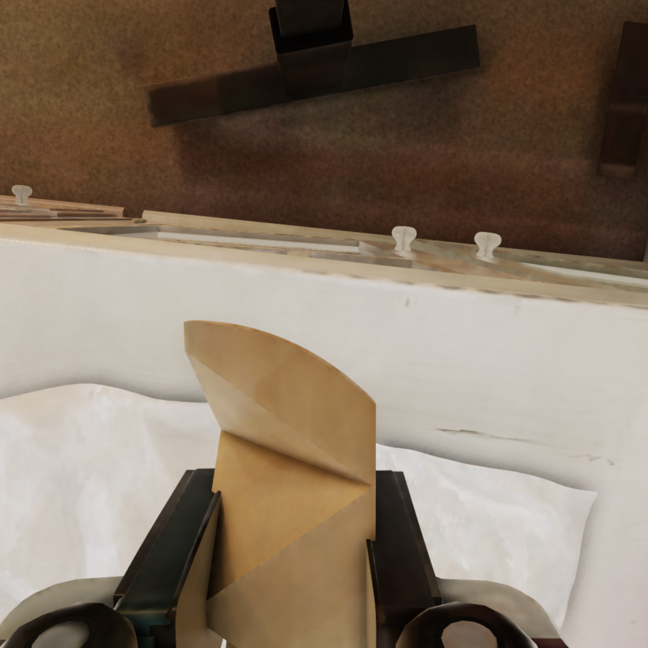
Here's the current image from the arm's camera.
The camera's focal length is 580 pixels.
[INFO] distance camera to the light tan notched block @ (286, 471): 3.1 in
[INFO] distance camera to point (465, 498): 7.3 in
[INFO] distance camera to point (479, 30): 46.1 in
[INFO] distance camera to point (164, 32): 45.8 in
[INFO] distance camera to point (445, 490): 7.3 in
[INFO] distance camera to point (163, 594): 2.4 in
